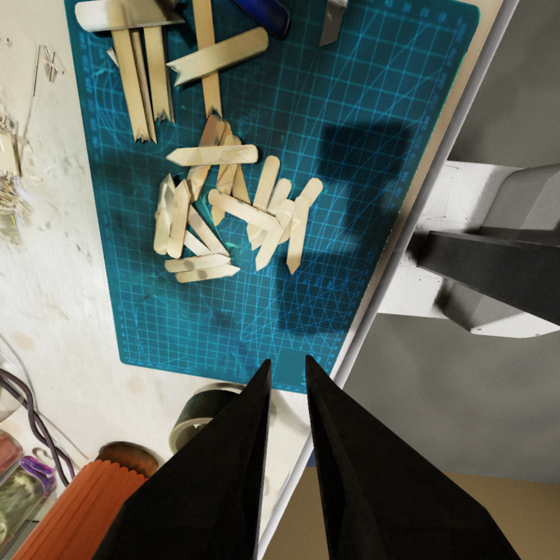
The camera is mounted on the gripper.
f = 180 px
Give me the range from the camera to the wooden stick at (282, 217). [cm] About 13.5 cm
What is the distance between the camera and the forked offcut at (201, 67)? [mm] About 108 mm
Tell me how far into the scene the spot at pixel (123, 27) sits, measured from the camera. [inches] About 4.0 in
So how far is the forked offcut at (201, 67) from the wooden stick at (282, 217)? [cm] About 9.5 cm
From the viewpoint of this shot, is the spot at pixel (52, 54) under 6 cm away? No
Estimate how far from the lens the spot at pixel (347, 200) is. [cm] About 13.7 cm
